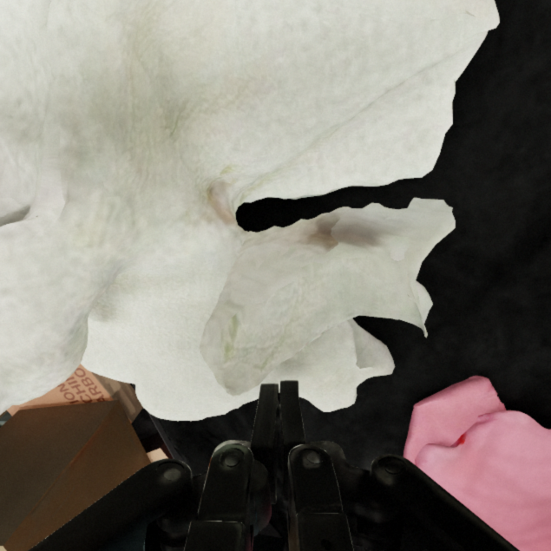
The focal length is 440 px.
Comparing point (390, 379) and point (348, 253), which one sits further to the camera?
point (390, 379)

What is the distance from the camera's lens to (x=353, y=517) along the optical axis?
0.394 feet

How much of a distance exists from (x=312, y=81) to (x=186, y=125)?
4.6 centimetres

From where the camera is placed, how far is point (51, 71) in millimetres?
127

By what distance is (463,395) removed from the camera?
21.6cm

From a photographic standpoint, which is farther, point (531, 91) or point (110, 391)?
point (110, 391)

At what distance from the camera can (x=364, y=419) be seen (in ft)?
0.81

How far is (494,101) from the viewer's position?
159mm

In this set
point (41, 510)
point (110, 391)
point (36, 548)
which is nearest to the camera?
point (36, 548)

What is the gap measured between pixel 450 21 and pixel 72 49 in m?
0.11

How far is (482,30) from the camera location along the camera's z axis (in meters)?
0.13

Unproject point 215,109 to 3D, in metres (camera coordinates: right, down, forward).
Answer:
(-0.021, -0.058, 0.152)

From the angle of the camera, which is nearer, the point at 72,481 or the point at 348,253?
the point at 348,253

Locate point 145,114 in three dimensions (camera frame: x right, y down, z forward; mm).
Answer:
(-40, -50, 136)

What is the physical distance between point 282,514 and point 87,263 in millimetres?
222

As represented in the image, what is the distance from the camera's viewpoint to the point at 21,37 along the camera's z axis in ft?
0.46

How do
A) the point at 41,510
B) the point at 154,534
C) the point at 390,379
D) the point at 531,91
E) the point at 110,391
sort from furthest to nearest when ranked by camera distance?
the point at 110,391
the point at 41,510
the point at 390,379
the point at 531,91
the point at 154,534

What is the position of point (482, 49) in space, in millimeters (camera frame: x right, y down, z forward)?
(74, -81, 152)

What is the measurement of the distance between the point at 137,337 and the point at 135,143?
94mm

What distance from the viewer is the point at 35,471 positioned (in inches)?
26.47

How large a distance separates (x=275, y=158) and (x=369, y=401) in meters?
0.15

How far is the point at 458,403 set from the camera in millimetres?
219

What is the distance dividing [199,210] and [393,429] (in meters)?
0.16
